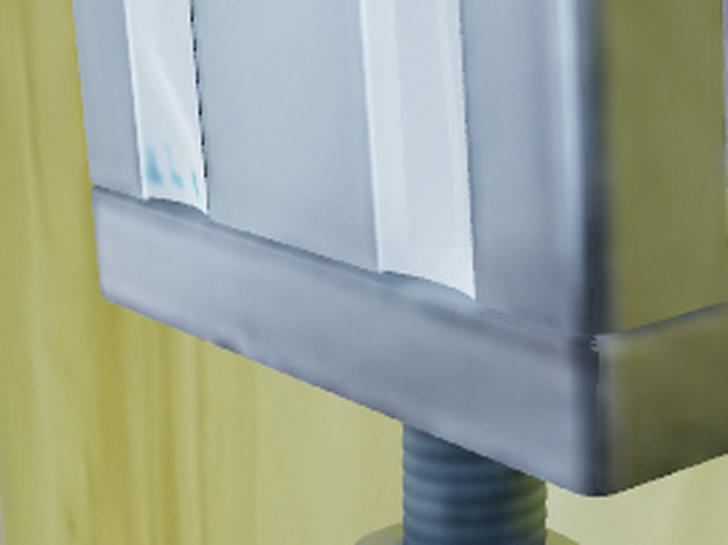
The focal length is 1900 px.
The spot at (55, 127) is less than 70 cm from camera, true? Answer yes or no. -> Yes.
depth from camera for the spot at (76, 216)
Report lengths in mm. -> Approx. 415 mm.
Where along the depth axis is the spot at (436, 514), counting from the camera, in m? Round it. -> Approx. 0.13 m.
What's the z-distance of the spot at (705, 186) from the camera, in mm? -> Approx. 101 mm.
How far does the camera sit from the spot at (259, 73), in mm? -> Approx. 121 mm.
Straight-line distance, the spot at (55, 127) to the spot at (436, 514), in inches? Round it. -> Approx. 11 in.
